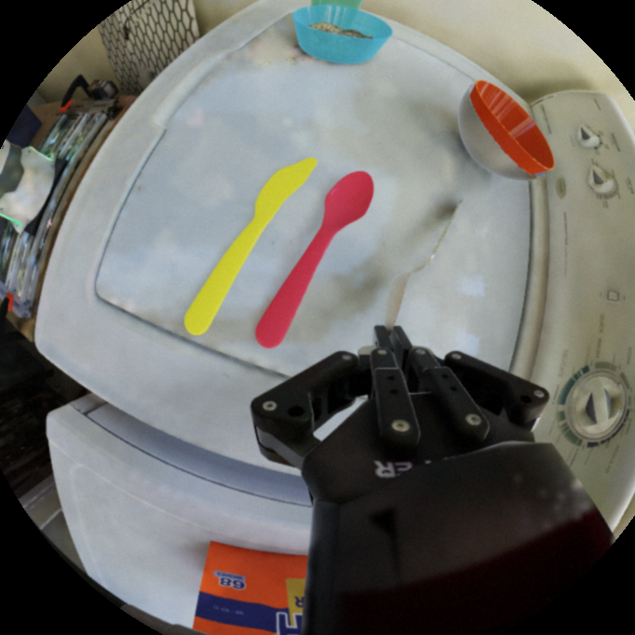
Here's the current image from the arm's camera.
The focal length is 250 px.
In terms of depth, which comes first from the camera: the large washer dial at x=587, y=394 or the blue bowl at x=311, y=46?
large washer dial

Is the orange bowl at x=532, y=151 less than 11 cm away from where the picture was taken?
No.

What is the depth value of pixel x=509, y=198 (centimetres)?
22.0

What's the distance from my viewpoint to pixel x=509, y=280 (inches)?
8.6

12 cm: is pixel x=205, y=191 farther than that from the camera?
Yes.

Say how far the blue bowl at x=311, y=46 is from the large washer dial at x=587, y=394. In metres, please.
0.466

